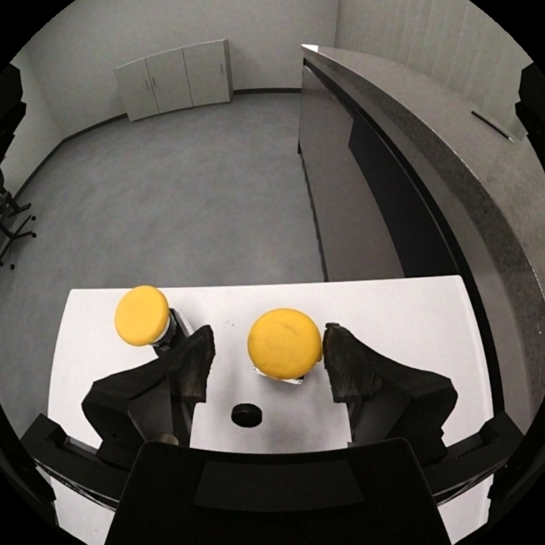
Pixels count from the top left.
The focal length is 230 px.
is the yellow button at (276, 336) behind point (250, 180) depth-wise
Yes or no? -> No.
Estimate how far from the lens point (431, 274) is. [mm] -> ~281 mm.
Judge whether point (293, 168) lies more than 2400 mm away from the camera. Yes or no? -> No.
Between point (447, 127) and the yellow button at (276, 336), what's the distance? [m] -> ~0.383 m.
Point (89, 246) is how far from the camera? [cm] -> ~119.5 cm.
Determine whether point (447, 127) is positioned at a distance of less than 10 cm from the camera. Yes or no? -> No.
